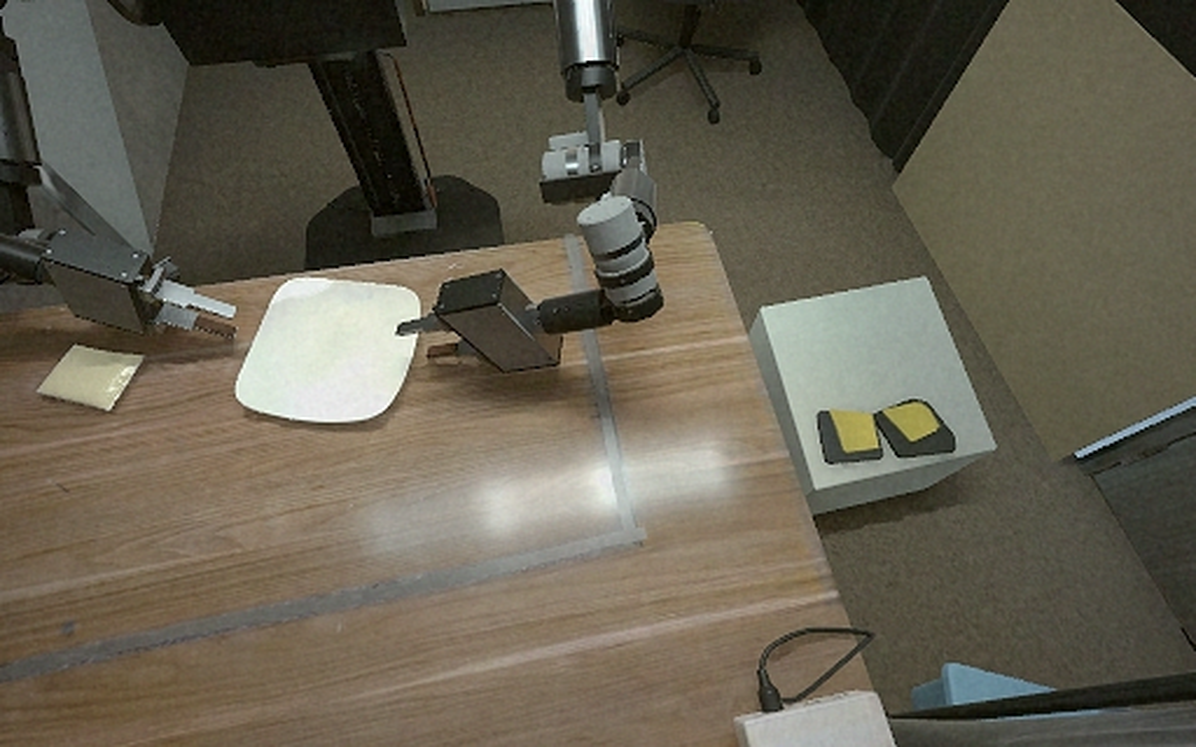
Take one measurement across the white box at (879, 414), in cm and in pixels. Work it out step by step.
Actual span ≈ 54.6 cm
Opposite edges: (837, 294), (907, 492)
Apparent span = sqrt((907 - 837)^2 + (492 - 294)^2) = 210 px
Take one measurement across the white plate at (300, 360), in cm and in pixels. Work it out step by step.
Actual span ≈ 21.4 cm
Opposite edges: (252, 342), (411, 360)
Apparent span = sqrt((411 - 252)^2 + (360 - 342)^2) = 160 px
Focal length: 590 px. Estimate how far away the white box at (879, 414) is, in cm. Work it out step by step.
Distance = focal length * actual span / apparent span = 590 * 54.6 / 210 = 153.4 cm
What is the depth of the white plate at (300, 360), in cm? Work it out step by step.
Distance = focal length * actual span / apparent span = 590 * 21.4 / 160 = 78.9 cm
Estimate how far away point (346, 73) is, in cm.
121.4
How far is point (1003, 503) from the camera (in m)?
1.62
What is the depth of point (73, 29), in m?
1.74
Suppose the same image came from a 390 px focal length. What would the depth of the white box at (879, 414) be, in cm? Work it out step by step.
Distance = focal length * actual span / apparent span = 390 * 54.6 / 210 = 101.4 cm
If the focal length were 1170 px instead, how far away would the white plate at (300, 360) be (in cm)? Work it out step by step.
Distance = focal length * actual span / apparent span = 1170 * 21.4 / 160 = 156.5 cm
